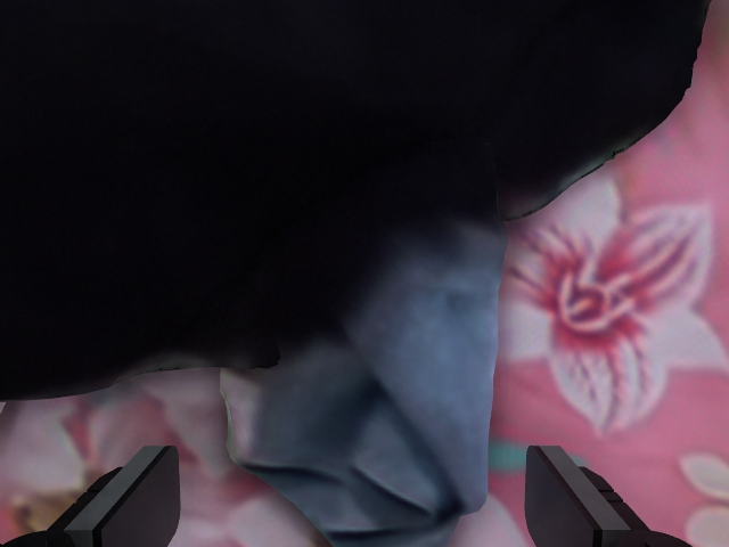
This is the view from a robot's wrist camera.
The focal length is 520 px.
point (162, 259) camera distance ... 138 mm
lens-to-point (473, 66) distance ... 144 mm
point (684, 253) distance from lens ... 157 mm
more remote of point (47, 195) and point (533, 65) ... point (533, 65)
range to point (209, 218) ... 139 mm
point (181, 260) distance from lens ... 141 mm
